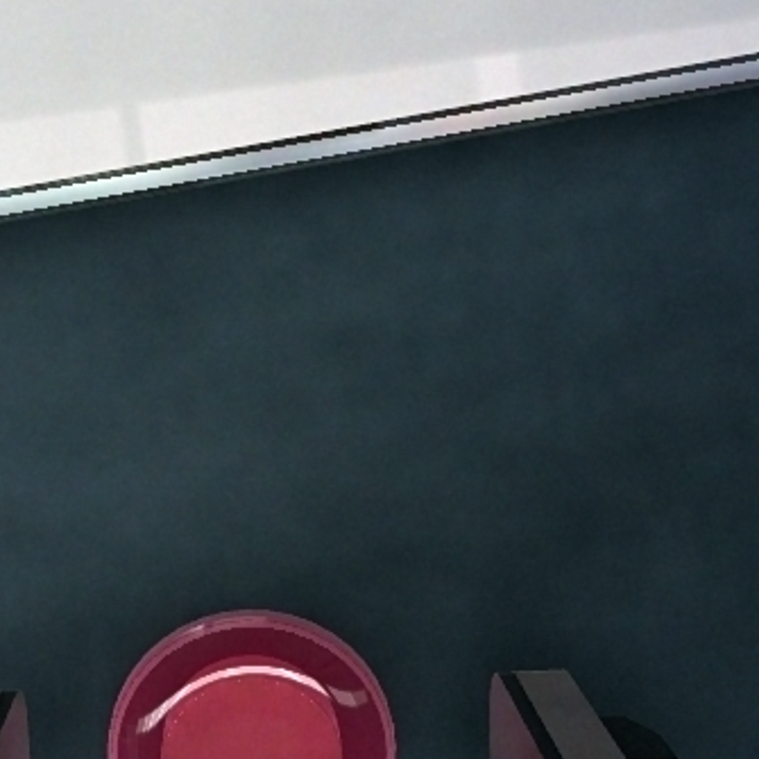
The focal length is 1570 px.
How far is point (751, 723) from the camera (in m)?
0.169
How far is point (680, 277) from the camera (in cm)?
15.9
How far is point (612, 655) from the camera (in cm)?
16.7
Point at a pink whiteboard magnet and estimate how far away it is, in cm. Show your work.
Pixel: (241, 689)
Edge pixels: (108, 747), (396, 747)
Size in the image = 396 - 108 = 288 px
Real size ≈ 3.0 cm
Distance from the camera = focal length * real size / size in the image = 1570 * 3.0 / 288 = 16.4 cm
